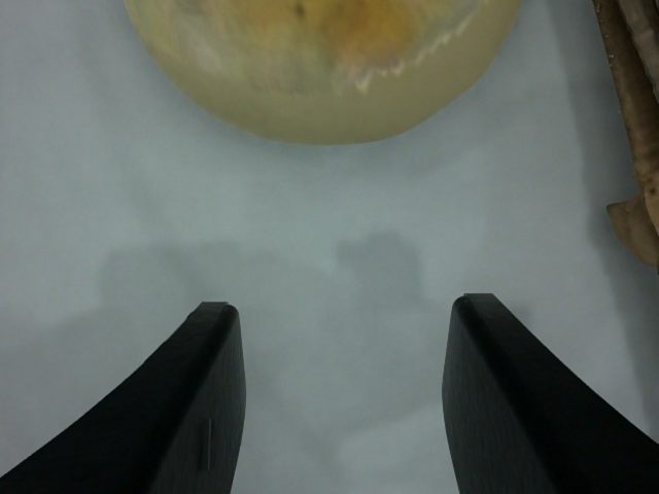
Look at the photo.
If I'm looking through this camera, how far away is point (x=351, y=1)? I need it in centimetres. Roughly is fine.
9 cm
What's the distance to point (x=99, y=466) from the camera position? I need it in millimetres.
49 mm
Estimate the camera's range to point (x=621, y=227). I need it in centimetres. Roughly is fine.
14 cm
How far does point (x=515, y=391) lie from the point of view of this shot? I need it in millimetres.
61 mm
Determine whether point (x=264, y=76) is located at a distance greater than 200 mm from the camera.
no
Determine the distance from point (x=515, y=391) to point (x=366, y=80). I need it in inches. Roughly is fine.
2 in
